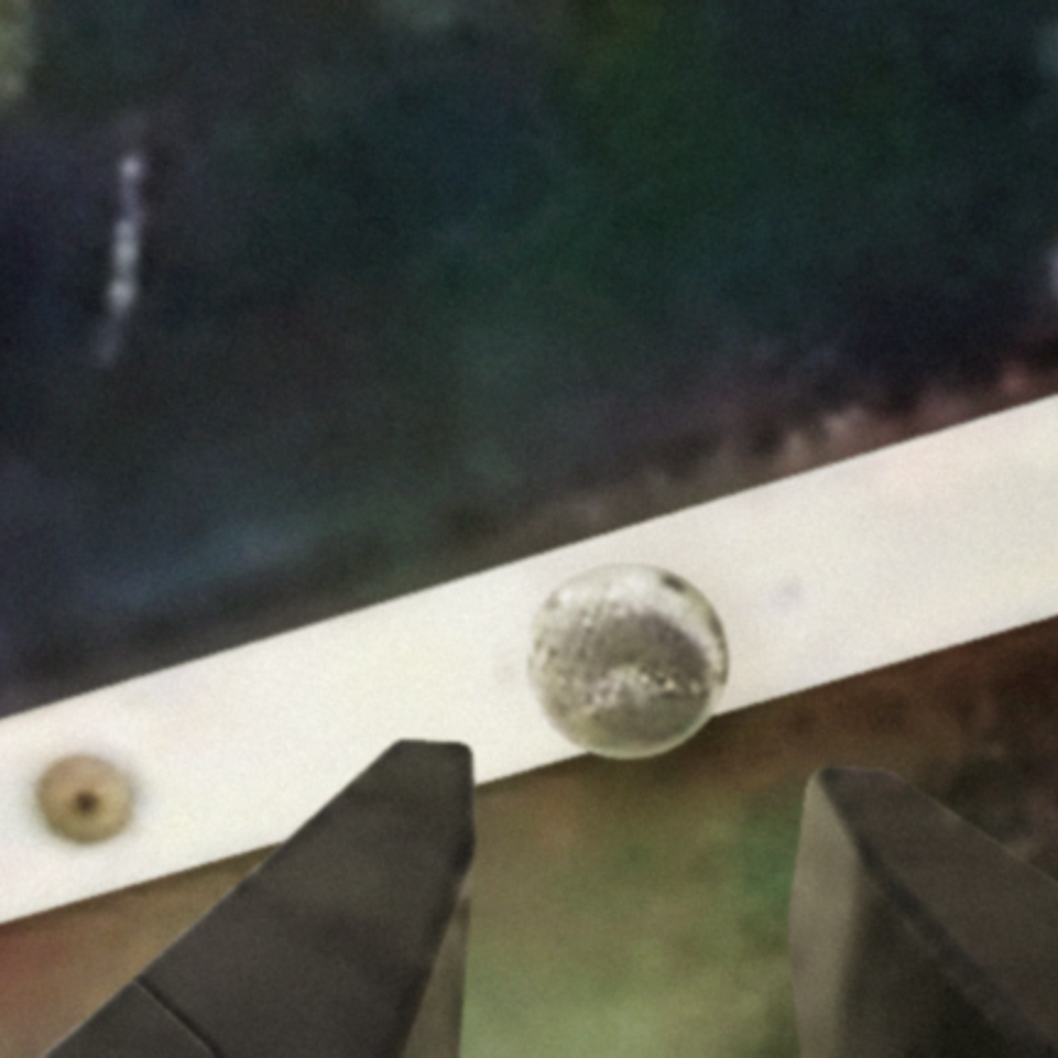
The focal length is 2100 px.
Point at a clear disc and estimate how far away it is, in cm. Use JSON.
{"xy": [613, 691], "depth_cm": 15.7}
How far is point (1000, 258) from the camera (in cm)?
15.6
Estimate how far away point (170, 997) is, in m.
0.076
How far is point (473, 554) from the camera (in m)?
0.165
